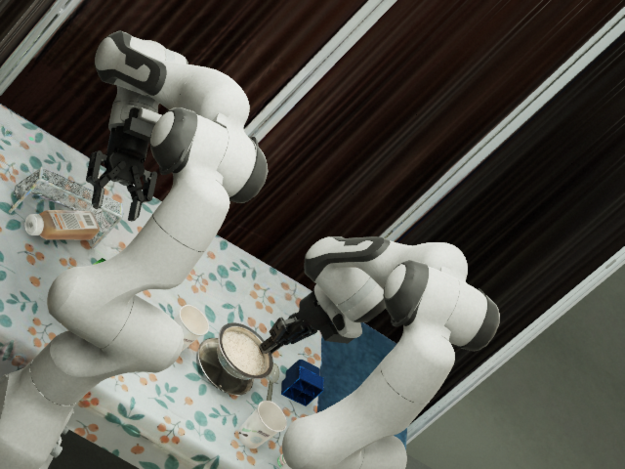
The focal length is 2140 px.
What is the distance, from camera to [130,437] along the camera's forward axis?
4168 mm

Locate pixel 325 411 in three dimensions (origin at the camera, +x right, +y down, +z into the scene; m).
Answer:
(0.024, 0.316, 3.819)

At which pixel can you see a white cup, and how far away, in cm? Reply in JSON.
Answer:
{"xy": [269, 416], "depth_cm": 428.5}

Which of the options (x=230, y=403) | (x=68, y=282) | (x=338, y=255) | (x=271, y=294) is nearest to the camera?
(x=68, y=282)

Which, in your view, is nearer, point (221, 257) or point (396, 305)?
point (396, 305)

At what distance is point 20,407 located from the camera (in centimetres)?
377.6

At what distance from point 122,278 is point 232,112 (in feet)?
1.152

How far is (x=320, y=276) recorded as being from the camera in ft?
13.503

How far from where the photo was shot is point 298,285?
4677 millimetres

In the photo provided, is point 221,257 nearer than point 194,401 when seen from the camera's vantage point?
No

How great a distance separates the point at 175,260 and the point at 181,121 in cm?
23.5

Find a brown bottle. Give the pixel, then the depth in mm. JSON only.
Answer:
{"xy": [82, 220], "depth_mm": 4296}

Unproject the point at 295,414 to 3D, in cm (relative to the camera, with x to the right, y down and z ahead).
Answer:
(-3.5, 37.2, 442.0)

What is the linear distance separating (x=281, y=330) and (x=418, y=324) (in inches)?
22.78

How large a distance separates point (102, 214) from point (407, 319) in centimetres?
87.5

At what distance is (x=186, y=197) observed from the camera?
11.820 feet

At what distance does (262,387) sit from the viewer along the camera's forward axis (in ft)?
14.456

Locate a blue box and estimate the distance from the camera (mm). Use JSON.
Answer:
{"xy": [308, 377], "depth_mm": 4414}

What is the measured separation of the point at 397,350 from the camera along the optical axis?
147.52 inches

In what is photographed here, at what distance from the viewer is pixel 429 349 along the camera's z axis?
12.180ft
